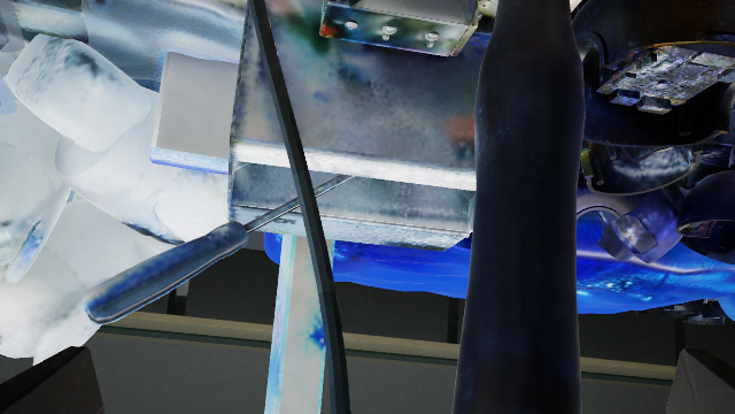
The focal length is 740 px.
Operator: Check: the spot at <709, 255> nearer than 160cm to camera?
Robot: yes
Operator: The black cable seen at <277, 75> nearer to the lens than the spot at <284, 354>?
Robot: yes
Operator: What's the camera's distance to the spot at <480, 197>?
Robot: approximately 0.226m
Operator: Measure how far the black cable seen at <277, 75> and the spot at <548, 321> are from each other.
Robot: approximately 0.107m
